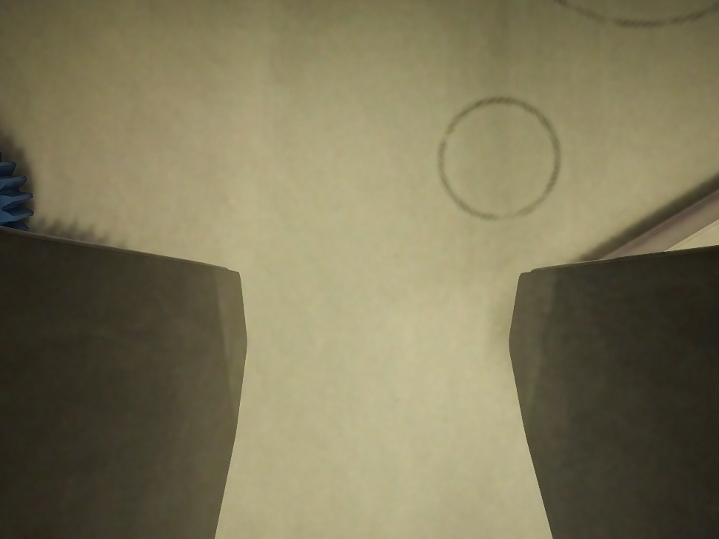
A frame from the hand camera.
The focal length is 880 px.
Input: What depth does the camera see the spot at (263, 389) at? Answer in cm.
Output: 17.6
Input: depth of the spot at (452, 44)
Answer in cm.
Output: 16.6
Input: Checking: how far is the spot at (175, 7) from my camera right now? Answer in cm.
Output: 16.5
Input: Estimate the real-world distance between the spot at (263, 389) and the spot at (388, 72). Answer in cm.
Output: 6.7
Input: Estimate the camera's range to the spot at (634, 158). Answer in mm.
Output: 170
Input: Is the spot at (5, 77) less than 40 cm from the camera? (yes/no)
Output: Yes.
